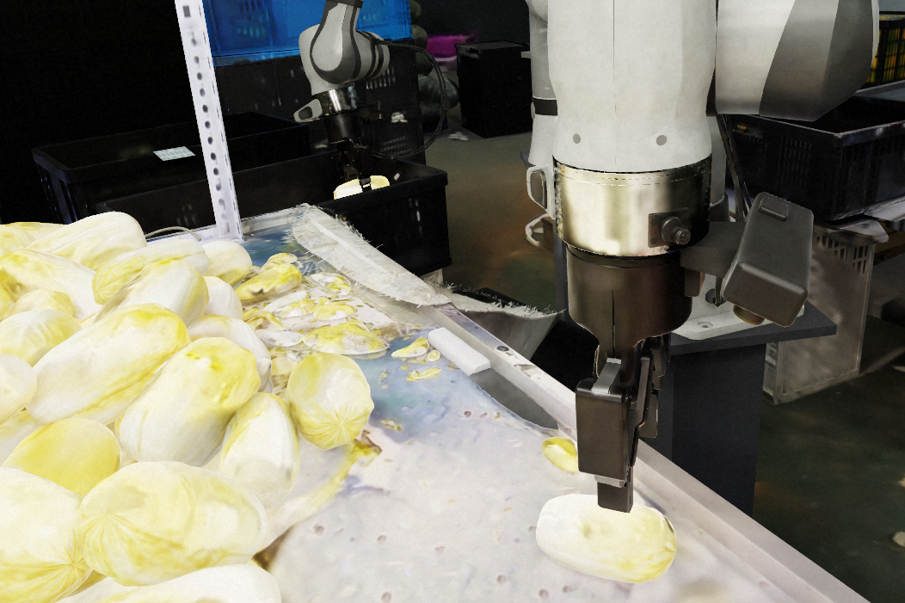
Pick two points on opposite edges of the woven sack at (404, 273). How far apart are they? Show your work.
True size ≈ 45.5 cm
Edges: (291, 226), (547, 334)
Size in the image = √((547 − 291)² + (334 − 226)²) = 278 px
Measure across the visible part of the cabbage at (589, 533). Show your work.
True size ≈ 9.8 cm
Edges: (537, 522), (675, 552)
Size in the image = √((675 − 537)² + (552 − 522)²) = 141 px
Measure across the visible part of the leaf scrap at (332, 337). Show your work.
True size ≈ 9.3 cm
Edges: (303, 337), (379, 337)
Size in the image = 379 − 303 = 76 px
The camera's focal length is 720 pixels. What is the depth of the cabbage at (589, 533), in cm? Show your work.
Distance from the camera = focal length × true size ÷ size in the image = 720 × 9.8 ÷ 141 = 50.0 cm
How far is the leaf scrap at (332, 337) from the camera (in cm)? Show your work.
Distance from the camera = focal length × true size ÷ size in the image = 720 × 9.3 ÷ 76 = 88.1 cm
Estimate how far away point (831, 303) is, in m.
2.062
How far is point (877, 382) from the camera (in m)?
2.180
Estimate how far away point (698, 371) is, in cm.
85.5
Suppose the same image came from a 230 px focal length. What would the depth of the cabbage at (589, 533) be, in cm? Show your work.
Distance from the camera = focal length × true size ÷ size in the image = 230 × 9.8 ÷ 141 = 16.0 cm
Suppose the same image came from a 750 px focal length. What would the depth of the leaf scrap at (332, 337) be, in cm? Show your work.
Distance from the camera = focal length × true size ÷ size in the image = 750 × 9.3 ÷ 76 = 91.8 cm
